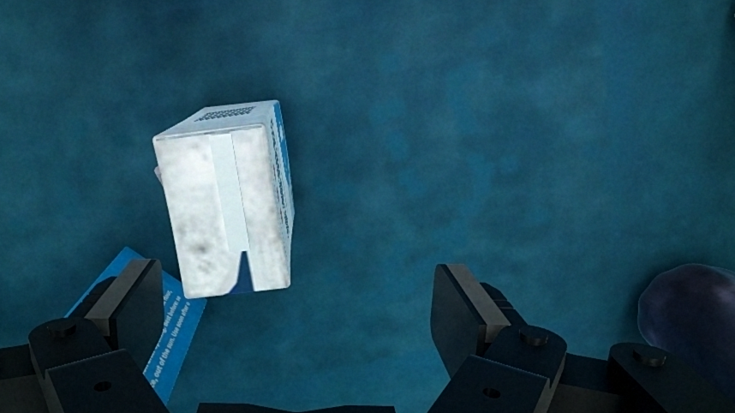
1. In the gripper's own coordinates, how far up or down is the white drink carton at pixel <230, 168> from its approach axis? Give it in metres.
Move the gripper 0.023 m up.
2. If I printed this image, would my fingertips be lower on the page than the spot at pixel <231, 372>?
No.
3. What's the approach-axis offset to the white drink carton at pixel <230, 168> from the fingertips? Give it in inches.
Still 2.2 in.
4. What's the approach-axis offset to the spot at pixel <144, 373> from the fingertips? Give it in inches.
Still 2.7 in.
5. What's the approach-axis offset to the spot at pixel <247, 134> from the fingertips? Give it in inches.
Still 2.3 in.
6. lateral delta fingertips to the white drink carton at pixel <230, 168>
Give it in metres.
0.024 m left or so.
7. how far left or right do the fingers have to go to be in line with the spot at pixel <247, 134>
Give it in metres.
That's 0.018 m left.
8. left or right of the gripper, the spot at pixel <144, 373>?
I'd say left.
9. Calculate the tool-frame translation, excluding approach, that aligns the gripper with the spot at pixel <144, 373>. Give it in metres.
The gripper should go 0.066 m left and 0.070 m down.
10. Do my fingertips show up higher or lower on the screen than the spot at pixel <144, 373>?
In the photo, the fingertips appear higher than the spot at pixel <144, 373>.
